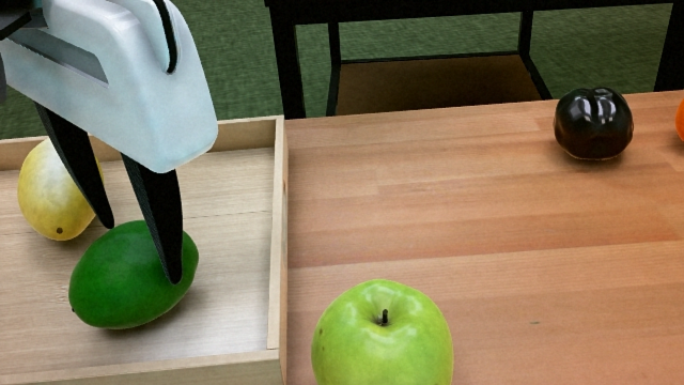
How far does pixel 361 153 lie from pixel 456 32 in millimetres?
1639

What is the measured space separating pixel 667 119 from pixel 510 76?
846 mm

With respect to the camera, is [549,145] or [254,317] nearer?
[254,317]

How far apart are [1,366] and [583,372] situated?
1.181 ft

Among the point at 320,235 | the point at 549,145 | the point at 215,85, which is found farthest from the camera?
the point at 215,85

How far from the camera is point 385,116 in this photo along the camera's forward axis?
65.9 centimetres

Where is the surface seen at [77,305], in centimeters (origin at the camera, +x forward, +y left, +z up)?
(38.6, 16.3, -7.0)

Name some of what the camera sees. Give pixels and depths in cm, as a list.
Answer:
- dark glossy vegetable [611,122]: 52.5 cm

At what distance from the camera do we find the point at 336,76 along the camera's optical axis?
1502 millimetres

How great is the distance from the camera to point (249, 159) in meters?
0.588

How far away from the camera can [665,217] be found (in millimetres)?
489

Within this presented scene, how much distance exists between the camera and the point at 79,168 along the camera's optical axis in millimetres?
409

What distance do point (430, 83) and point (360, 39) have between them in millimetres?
752

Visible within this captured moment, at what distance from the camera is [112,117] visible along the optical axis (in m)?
0.293

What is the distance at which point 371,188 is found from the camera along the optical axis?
54.8 cm

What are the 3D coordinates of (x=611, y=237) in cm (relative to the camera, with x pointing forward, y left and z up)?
(47.3, -20.4, -3.4)

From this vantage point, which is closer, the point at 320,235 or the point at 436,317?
the point at 436,317

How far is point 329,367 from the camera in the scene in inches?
12.39
